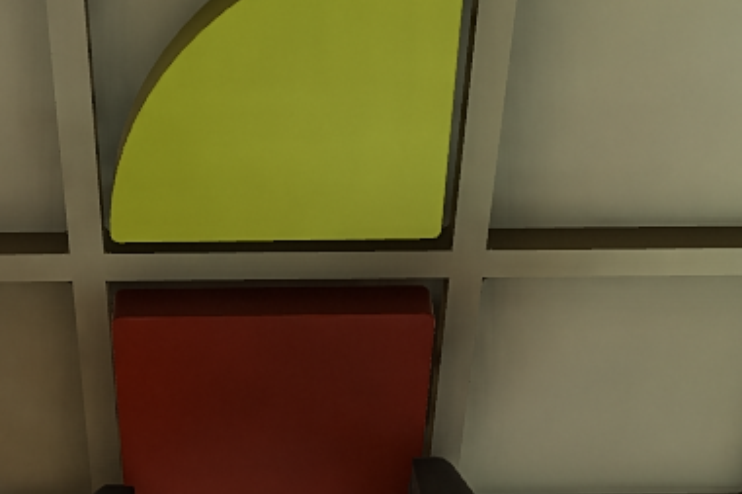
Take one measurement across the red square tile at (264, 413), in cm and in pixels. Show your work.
Physical size ~ 2.5 cm
Edge pixels: (119, 415), (425, 411)
Size in the image = sqrt((425 - 119)**2 + (415 - 411)**2) = 306 px
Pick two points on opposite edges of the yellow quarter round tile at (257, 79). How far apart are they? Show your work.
Physical size ~ 2.2 cm
Edge pixels: (144, 79), (454, 79)
Size in the image = 454 - 144 = 310 px
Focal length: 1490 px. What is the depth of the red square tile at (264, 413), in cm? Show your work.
Distance from the camera = focal length * physical size / size in the image = 1490 * 2.5 / 306 = 12.2 cm
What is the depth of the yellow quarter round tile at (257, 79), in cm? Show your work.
Distance from the camera = focal length * physical size / size in the image = 1490 * 2.2 / 310 = 10.6 cm
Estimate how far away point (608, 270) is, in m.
0.116
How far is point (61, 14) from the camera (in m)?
0.101
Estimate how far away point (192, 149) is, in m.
0.107
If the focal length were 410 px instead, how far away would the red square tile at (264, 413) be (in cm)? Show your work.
Distance from the camera = focal length * physical size / size in the image = 410 * 2.5 / 306 = 3.3 cm
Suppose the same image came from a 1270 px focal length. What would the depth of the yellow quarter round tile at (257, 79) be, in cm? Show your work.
Distance from the camera = focal length * physical size / size in the image = 1270 * 2.2 / 310 = 9.0 cm
